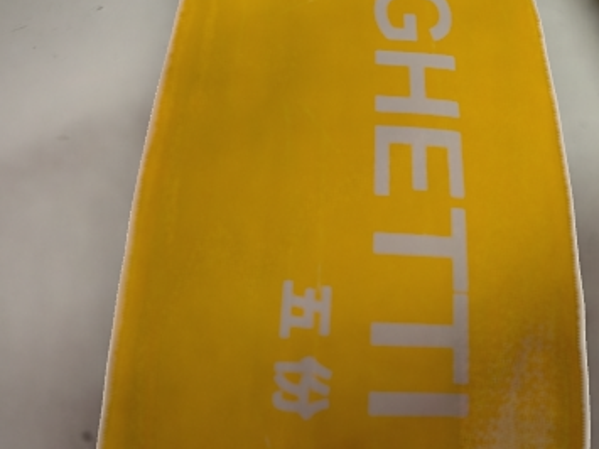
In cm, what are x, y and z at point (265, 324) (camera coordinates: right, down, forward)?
(-0.5, 1.4, 8.6)

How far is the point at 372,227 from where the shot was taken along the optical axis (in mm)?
92

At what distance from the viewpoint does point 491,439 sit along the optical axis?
0.080 m

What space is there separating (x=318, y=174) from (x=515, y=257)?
0.113 ft

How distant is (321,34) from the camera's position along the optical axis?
10.8cm

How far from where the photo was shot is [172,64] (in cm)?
11.4

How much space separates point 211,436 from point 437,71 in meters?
0.072

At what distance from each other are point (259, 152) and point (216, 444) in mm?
47

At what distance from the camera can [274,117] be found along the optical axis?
101 millimetres

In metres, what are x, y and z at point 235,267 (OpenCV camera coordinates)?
(-0.010, 0.006, 0.091)

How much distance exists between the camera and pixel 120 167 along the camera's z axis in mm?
154

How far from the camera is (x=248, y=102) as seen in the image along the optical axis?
0.341 feet

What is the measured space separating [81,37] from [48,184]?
5.2cm

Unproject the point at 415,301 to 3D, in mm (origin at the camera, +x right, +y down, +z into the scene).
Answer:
(17, 11, 87)

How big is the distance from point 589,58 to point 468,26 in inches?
2.42

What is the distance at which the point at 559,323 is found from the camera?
0.089m

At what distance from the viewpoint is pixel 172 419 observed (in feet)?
0.268
